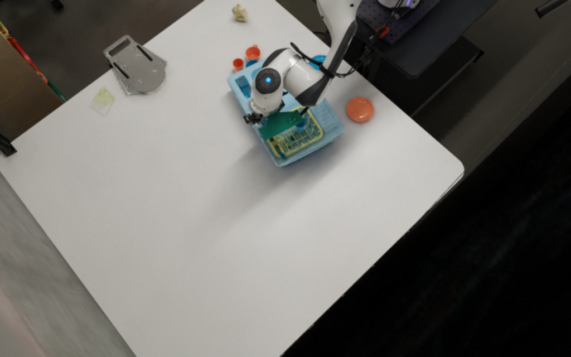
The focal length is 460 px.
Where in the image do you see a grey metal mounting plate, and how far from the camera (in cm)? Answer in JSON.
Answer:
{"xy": [144, 78], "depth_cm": 173.7}

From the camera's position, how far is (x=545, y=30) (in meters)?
2.57

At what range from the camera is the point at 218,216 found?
1.57 metres

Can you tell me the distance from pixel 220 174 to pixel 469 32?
177.0 cm

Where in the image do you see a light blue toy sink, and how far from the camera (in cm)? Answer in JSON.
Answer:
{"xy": [323, 107], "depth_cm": 158.6}

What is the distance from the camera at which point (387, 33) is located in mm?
1654

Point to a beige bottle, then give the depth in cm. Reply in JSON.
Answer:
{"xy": [241, 11], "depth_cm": 177.9}

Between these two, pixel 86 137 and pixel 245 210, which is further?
pixel 86 137

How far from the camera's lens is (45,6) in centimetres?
270.4

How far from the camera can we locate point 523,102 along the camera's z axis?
2.42 m

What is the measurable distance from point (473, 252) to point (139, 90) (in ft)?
4.18

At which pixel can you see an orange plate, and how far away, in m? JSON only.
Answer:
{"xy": [361, 113], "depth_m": 1.685}

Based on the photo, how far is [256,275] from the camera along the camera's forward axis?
59.07 inches

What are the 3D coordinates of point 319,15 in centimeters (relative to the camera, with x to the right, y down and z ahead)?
(19.3, -92.8, 263.6)

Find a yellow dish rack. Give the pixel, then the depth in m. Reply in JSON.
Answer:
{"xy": [277, 155], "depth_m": 1.526}

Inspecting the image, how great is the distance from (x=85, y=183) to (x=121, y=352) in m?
0.61

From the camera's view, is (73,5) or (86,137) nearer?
(86,137)

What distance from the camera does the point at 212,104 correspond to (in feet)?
5.63

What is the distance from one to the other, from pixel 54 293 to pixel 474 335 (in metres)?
1.09

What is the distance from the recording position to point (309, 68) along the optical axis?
1.25 m

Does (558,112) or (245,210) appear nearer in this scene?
(245,210)

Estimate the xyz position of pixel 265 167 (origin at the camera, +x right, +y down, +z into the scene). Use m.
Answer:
(-0.070, -0.038, 1.627)
